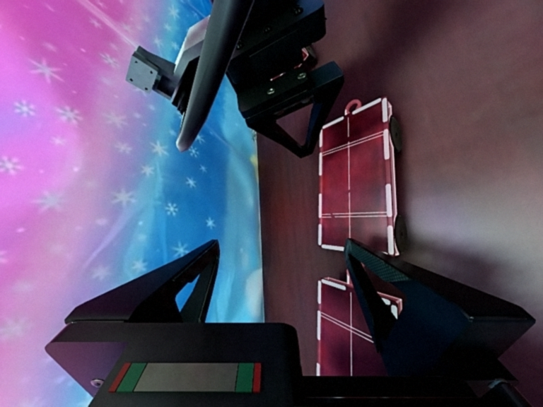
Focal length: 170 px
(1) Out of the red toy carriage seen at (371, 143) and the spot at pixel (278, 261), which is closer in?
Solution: the red toy carriage seen at (371, 143)
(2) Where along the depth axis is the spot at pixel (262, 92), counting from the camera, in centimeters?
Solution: around 11.4 cm
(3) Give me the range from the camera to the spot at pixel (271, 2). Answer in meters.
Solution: around 0.104 m
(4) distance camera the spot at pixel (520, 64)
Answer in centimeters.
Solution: around 13.3 cm
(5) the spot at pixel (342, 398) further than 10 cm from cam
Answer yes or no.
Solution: no
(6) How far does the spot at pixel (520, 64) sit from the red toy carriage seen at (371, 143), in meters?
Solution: around 0.111 m
